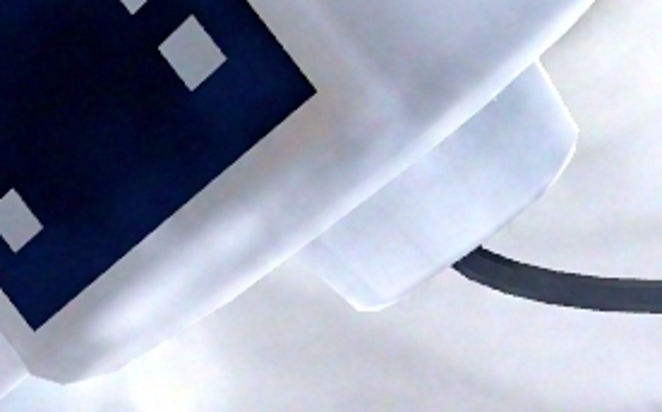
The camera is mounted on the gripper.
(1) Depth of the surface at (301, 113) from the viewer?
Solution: The camera sees the surface at (301, 113) at a depth of 14 centimeters.
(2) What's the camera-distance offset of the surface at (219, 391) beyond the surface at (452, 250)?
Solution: From the camera, the surface at (219, 391) is more distant than the surface at (452, 250) by 14 centimeters.
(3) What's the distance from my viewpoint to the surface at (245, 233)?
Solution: From where the picture was taken, the surface at (245, 233) is about 15 centimeters away.
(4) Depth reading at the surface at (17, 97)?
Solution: The depth of the surface at (17, 97) is 16 centimeters.
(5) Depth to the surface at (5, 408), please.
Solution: The scene depth at the surface at (5, 408) is 36 centimeters.
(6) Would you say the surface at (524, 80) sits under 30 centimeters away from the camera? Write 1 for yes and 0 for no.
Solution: 1
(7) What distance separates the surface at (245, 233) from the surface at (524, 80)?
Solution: The surface at (245, 233) and the surface at (524, 80) are 7 centimeters apart.
